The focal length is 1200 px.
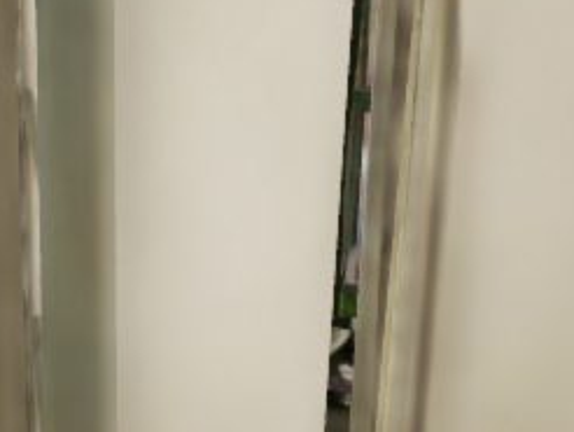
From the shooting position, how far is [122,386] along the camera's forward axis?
3.28 inches

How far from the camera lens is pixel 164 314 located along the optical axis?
0.269 feet

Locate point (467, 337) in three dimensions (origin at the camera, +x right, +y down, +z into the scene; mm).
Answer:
(13, 8, 85)

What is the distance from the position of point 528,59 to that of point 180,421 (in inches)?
1.35

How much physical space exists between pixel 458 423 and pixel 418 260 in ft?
0.05

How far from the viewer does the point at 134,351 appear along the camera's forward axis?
0.271 ft

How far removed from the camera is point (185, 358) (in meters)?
0.08

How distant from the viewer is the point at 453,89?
0.08m

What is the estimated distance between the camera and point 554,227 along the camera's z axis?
0.08 metres

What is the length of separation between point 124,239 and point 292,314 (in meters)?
0.01

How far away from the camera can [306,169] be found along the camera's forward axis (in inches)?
3.14

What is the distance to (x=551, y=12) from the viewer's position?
0.255 feet

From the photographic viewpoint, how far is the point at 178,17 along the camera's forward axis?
2.97 inches

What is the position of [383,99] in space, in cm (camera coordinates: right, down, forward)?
(2.5, -3.0, 31.6)

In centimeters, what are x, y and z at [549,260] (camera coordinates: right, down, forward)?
(1.8, 0.3, 8.3)

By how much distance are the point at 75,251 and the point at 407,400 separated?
0.102 feet
